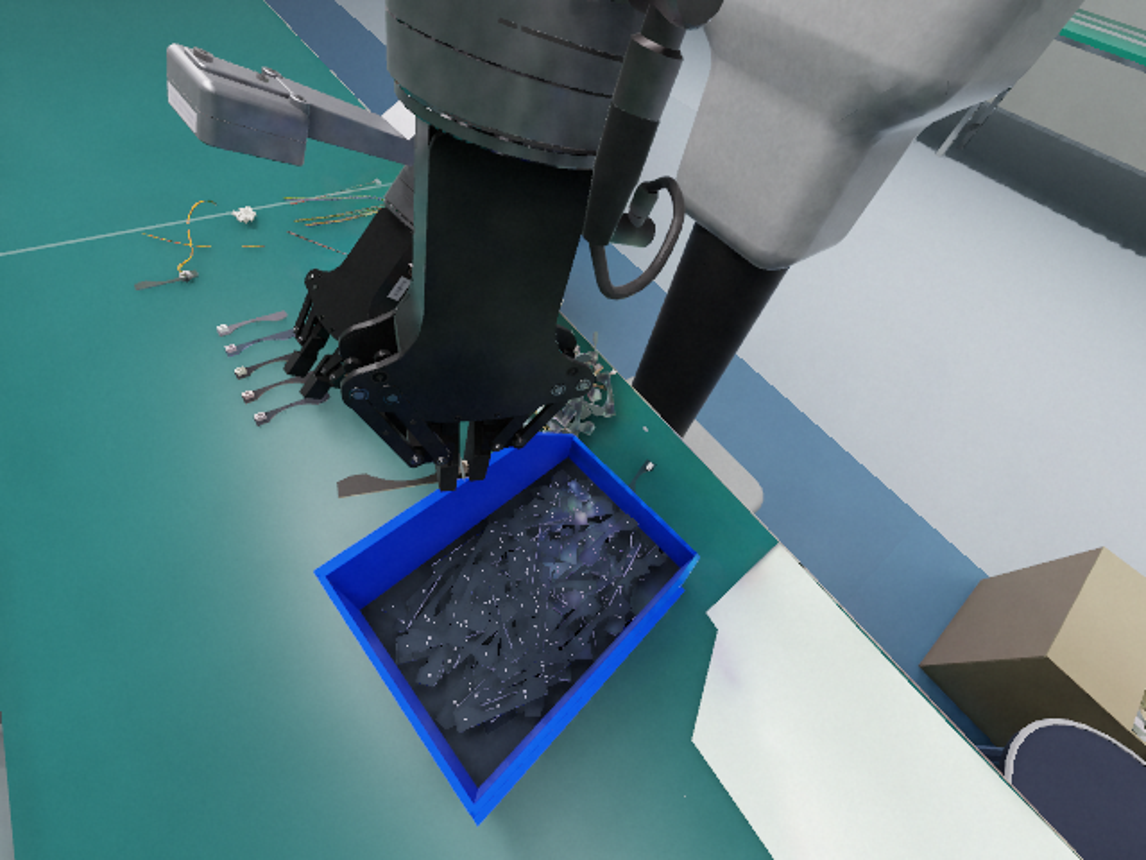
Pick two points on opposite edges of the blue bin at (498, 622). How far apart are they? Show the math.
Actual span: about 18.8 cm
Opposite edges: (395, 698), (663, 521)
Span in the image = sqrt((663 - 395)^2 + (698 - 521)^2) = 321 px
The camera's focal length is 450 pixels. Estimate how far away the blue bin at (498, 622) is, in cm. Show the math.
Depth = focal length * actual span / span in the image = 450 * 18.8 / 321 = 26.4 cm
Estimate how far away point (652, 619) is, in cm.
22.5
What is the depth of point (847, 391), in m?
1.714
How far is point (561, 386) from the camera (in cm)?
17.2
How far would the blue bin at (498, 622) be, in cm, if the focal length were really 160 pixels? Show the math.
Depth = focal length * actual span / span in the image = 160 * 18.8 / 321 = 9.4 cm
